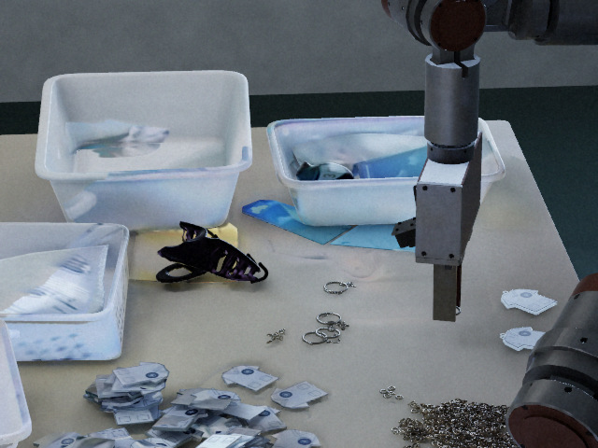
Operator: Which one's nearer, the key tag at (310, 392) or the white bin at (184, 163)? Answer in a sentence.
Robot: Depth-wise, of the key tag at (310, 392) and the white bin at (184, 163), the nearer is the key tag.
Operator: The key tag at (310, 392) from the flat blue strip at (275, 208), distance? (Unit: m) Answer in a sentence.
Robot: The key tag at (310, 392) and the flat blue strip at (275, 208) sit about 0.45 m from each other.
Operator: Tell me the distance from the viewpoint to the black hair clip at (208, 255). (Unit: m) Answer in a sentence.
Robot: From the lens, the black hair clip at (208, 255) is about 2.36 m away.
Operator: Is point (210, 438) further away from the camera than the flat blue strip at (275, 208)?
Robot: no
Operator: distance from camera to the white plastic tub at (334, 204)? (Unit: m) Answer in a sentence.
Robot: The camera depth at the white plastic tub at (334, 204) is 2.48 m.
